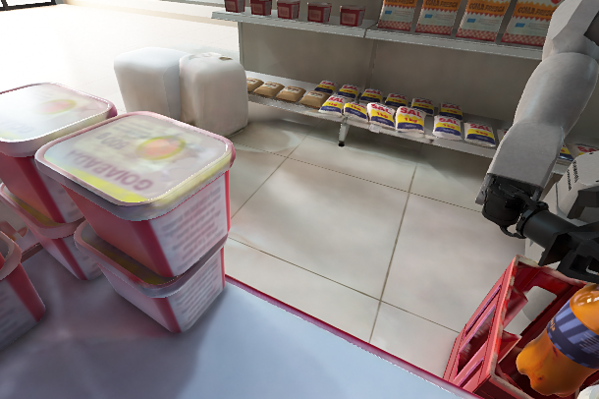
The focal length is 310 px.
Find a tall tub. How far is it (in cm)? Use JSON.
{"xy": [146, 207], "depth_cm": 16.0}
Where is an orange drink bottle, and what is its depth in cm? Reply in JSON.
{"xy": [583, 324], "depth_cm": 46.1}
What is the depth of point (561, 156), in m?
1.263
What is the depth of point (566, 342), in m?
0.490
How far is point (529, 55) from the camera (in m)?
1.209
